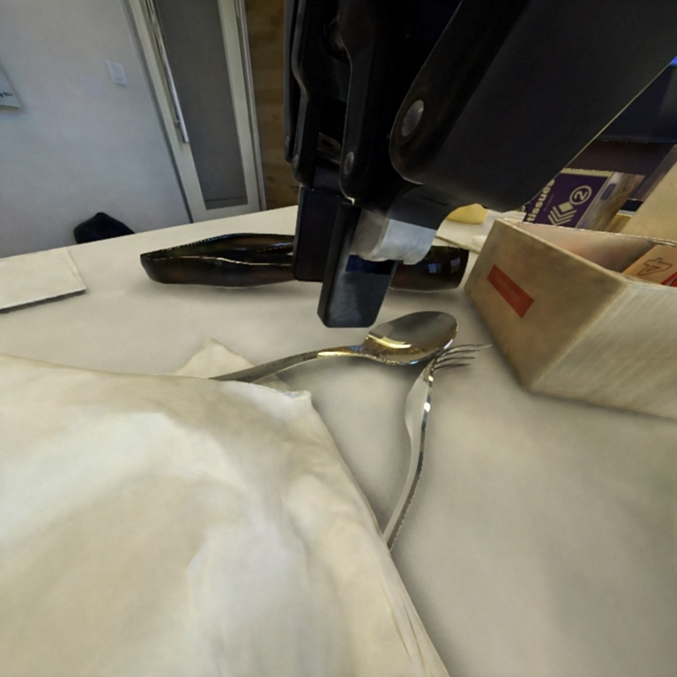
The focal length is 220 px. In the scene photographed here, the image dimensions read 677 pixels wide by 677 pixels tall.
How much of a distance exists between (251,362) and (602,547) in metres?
0.148

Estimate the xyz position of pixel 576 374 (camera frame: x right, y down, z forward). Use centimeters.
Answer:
(11.5, 1.7, 10.8)

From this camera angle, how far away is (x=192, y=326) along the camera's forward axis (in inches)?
5.56

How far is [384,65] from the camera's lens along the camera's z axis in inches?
1.57

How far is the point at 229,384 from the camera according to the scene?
7.4cm

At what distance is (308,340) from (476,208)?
0.554 meters

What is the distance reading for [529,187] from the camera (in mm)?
39

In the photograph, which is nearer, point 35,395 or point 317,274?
point 35,395

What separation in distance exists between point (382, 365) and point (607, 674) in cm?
10.6

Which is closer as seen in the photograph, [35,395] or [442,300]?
[35,395]

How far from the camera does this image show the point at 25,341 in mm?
120

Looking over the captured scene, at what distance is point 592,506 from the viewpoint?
0.081 metres

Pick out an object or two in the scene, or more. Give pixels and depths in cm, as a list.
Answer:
- silver spoon (423,330): 14.3 cm
- silver fork (414,420): 8.8 cm

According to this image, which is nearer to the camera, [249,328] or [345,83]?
[345,83]

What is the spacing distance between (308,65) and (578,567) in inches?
6.62

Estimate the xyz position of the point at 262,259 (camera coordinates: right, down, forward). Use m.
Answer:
(-0.058, -0.060, 0.171)

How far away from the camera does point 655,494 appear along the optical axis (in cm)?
8.6

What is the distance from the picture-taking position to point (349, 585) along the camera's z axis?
47mm
